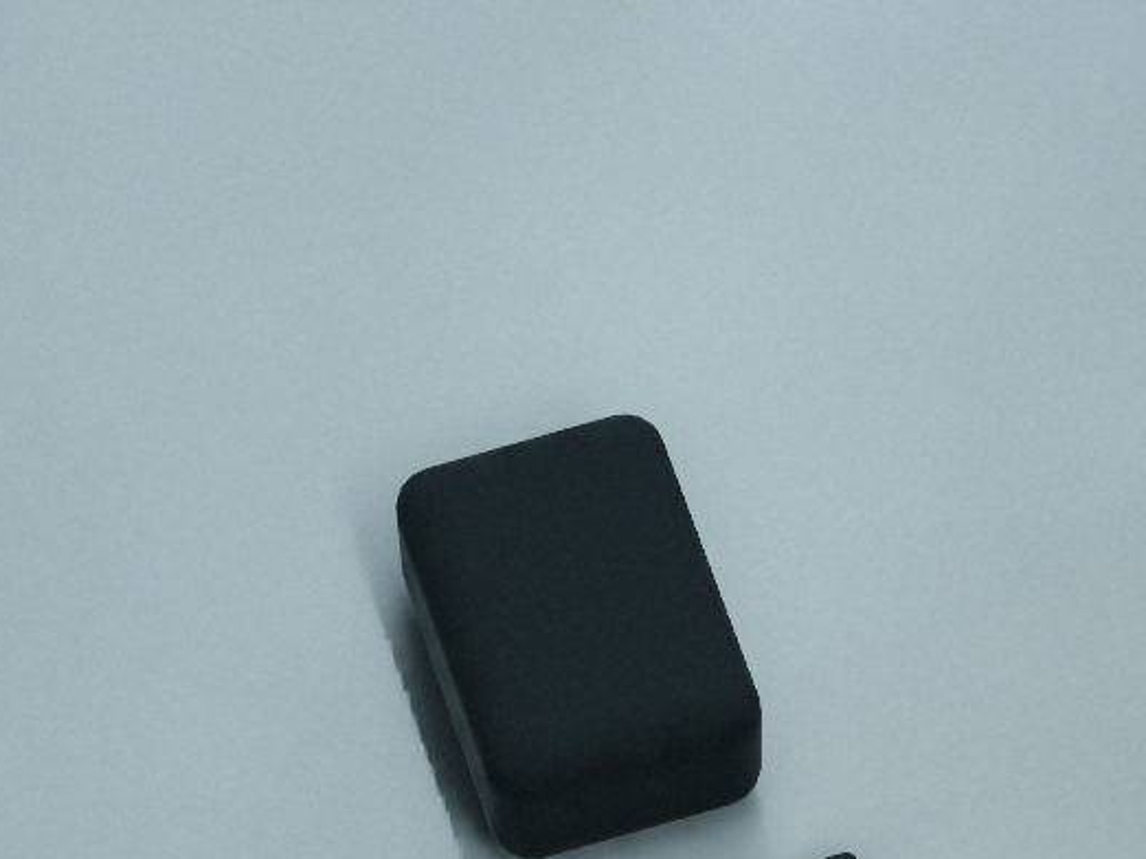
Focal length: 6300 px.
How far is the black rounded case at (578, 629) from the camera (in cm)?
226.6
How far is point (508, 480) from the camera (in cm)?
224.2
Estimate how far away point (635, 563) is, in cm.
222.0
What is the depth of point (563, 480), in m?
2.24
